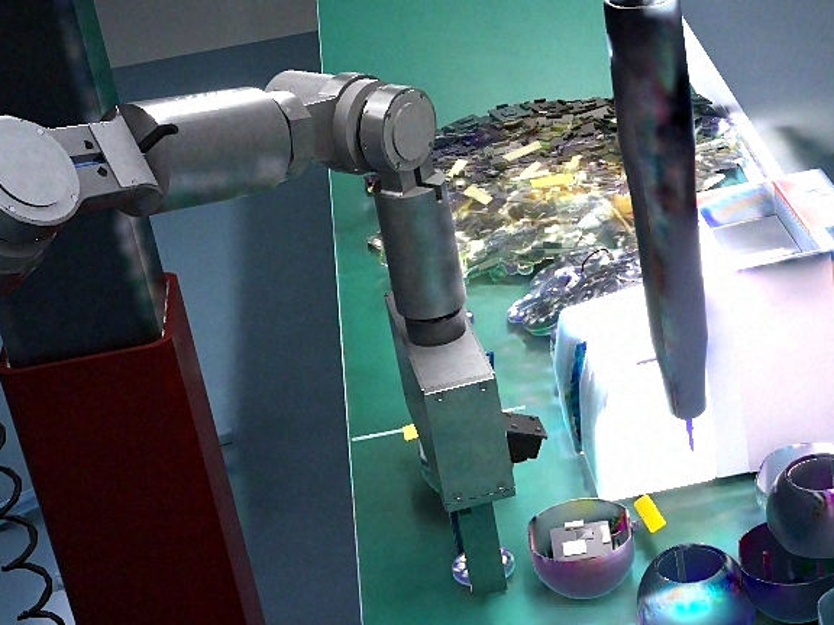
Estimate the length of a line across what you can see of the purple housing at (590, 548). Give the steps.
Physical size ≈ 7.0 cm
Opposite edges: (530, 548), (635, 548)
Apparent size = 635 − 530 = 105 px
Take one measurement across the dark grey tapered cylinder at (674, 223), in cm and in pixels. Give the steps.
Physical size ≈ 4.0 cm
Opposite edges: (634, 228), (699, 220)
Apparent size = √((699 − 634)² + (228 − 220)²) = 65 px
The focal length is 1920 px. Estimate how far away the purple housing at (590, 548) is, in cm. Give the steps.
Depth = focal length × physical size / apparent size = 1920 × 7.0 / 105 = 128.0 cm
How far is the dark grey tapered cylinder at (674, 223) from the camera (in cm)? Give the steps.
Depth = focal length × physical size / apparent size = 1920 × 4.0 / 65 = 118.2 cm
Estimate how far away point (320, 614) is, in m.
2.63
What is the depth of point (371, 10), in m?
2.38
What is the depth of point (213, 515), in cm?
156.4
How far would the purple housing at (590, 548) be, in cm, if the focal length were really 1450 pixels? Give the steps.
Depth = focal length × physical size / apparent size = 1450 × 7.0 / 105 = 96.7 cm
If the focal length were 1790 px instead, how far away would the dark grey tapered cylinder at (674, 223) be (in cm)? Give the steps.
Depth = focal length × physical size / apparent size = 1790 × 4.0 / 65 = 110.2 cm
